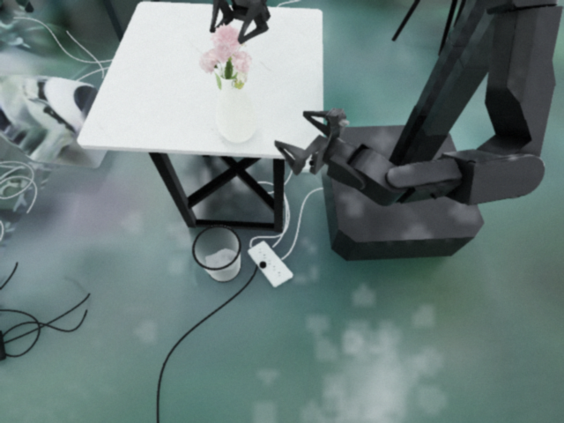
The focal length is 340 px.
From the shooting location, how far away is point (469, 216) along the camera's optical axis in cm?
139.2

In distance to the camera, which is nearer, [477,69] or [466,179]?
[466,179]

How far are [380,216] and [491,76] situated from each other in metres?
0.802

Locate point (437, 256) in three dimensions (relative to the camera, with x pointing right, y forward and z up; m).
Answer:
(0.703, 1.518, -0.201)

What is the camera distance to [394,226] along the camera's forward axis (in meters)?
1.364

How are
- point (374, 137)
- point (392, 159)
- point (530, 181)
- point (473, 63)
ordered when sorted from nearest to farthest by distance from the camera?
1. point (530, 181)
2. point (473, 63)
3. point (392, 159)
4. point (374, 137)

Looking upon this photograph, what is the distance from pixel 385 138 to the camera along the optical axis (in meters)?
1.588

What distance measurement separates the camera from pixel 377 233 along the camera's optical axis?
134.8 cm

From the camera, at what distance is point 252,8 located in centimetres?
69.8

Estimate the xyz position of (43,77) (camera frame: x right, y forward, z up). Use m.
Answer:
(-1.121, 1.579, 0.632)

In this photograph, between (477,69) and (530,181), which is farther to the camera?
(477,69)

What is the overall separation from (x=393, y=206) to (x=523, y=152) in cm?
77.0

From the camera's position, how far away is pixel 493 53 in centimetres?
62.2

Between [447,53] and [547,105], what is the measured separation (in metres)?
0.453

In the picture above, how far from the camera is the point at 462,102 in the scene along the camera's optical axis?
101.8 cm

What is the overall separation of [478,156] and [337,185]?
82.6cm

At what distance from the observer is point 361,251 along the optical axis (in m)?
1.419

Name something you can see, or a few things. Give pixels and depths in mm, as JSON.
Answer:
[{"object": "white power strip", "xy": [278, 274], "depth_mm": 1490}, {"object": "translucent waste bin", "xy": [226, 245], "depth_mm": 1516}, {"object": "vase", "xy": [240, 112], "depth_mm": 851}, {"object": "pink artificial flower bouquet", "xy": [229, 37], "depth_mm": 726}]
